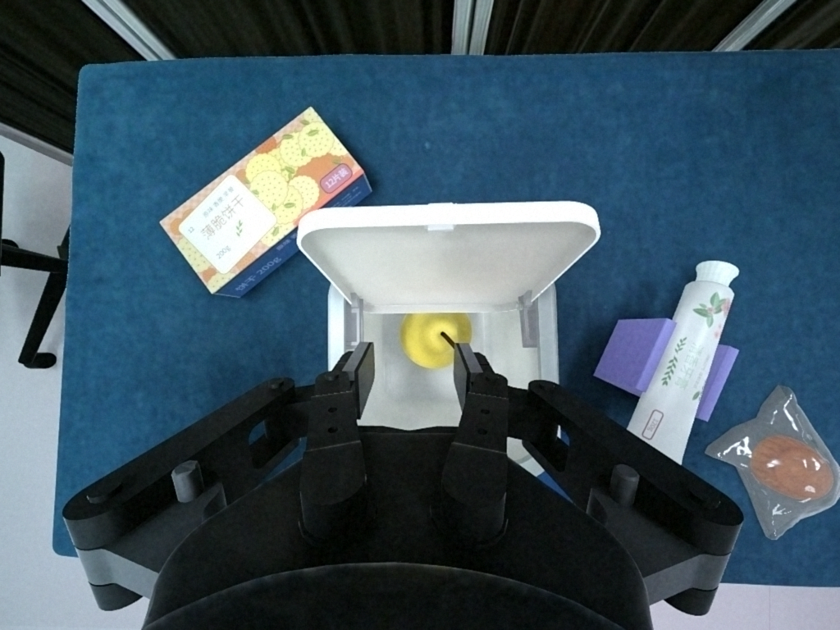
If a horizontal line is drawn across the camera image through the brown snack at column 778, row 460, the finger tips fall above it.
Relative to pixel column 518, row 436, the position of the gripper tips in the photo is higher.
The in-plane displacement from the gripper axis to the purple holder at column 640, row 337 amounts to 22.3 cm right and 3.7 cm down.
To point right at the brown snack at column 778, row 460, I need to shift 37.8 cm right and 16.6 cm down.
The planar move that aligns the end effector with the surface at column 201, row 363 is 26.1 cm left and 8.8 cm down.
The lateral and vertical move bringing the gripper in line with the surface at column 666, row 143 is 29.3 cm right and 16.5 cm up.
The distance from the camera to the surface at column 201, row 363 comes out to 36.1 cm.
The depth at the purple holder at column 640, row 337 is 29.9 cm.
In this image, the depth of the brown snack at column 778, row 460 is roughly 31.3 cm.
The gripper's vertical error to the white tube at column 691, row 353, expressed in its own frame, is 4.1 cm down.
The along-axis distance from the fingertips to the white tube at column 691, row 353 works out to 11.1 cm.
